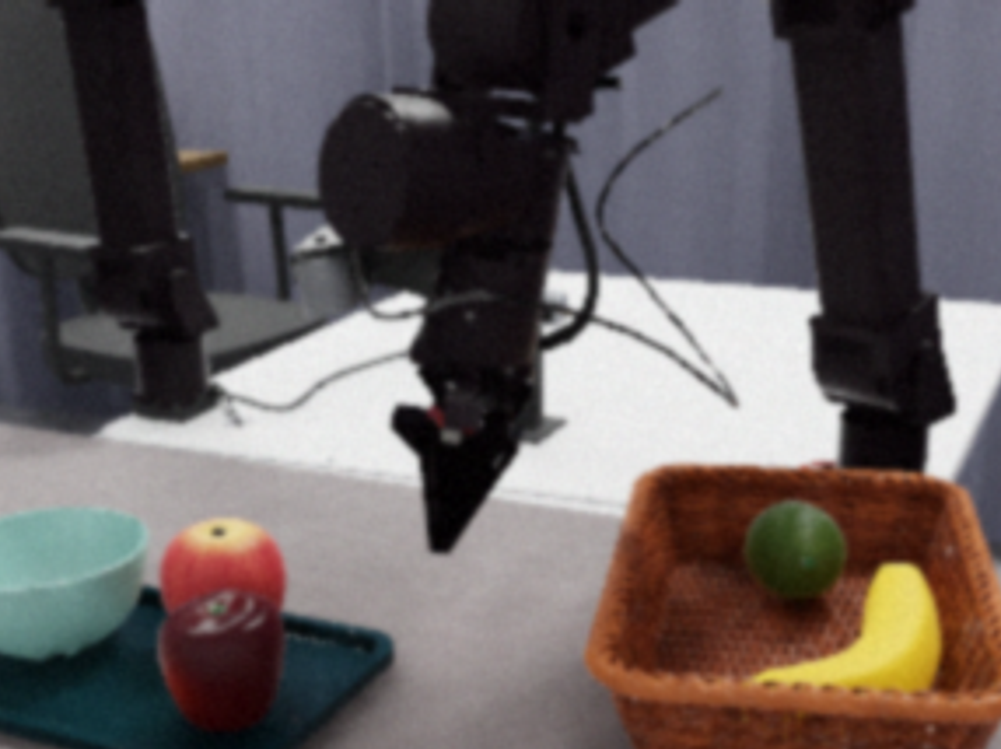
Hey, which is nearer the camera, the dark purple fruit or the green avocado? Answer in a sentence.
Between the dark purple fruit and the green avocado, the lens is nearest to the dark purple fruit.
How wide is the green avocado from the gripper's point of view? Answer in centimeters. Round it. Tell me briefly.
The true width of the green avocado is 6 centimetres.
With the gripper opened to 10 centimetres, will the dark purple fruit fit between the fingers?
yes
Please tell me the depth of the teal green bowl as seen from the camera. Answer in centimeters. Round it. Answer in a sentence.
The teal green bowl appears at a camera distance of 75 centimetres.
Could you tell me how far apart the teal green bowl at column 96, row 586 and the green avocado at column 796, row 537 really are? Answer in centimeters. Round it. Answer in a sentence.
The straight-line distance between the teal green bowl at column 96, row 586 and the green avocado at column 796, row 537 is 39 centimetres.
